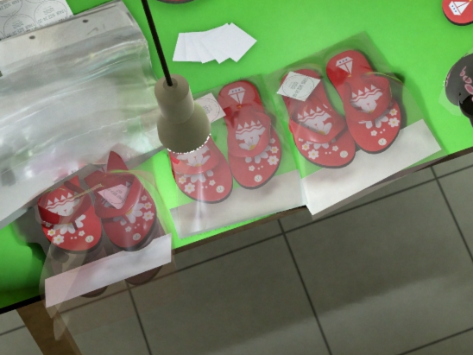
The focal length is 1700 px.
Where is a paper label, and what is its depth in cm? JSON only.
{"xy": [234, 38], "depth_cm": 247.9}
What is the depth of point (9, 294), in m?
2.33
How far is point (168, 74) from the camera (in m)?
1.79
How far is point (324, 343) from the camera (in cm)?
303.9
